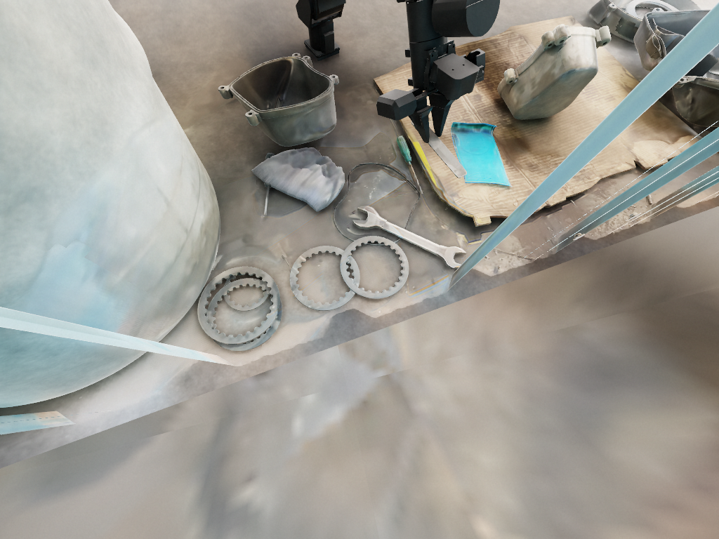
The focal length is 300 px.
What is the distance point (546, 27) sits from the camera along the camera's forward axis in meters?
0.777

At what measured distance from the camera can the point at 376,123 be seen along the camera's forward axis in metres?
0.649

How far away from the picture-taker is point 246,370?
0.443 metres

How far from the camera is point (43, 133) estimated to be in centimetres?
20.6

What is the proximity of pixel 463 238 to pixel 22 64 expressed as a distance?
0.546m

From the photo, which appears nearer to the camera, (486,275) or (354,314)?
(354,314)

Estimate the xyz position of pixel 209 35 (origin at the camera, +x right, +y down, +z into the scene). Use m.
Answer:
(-0.365, -0.571, 0.729)

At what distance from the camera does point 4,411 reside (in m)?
0.414

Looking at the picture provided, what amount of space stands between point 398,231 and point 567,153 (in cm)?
41.8

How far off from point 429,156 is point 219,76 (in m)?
0.511

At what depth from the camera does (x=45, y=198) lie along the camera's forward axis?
22.0 centimetres

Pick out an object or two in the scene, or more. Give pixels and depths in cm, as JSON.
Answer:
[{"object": "grey flat metal blade", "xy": [449, 159], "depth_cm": 54.6}, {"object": "grey metal component", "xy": [525, 92], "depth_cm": 59.7}, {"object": "grey deep housing", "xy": [271, 103], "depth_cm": 61.4}, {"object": "blue sandpaper sheet", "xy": [468, 145], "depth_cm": 61.8}, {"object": "silver open-end wrench", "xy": [444, 255], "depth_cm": 52.4}, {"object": "grey rag", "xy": [309, 175], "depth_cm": 54.6}]

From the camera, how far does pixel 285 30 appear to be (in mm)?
747

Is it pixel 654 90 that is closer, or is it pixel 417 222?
pixel 654 90

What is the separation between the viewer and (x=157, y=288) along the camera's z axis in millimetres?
367

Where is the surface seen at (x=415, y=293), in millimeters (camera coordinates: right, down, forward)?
(94, 40, 503)

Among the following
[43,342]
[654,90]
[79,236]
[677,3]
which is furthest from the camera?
[677,3]

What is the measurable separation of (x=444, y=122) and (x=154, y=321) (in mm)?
557
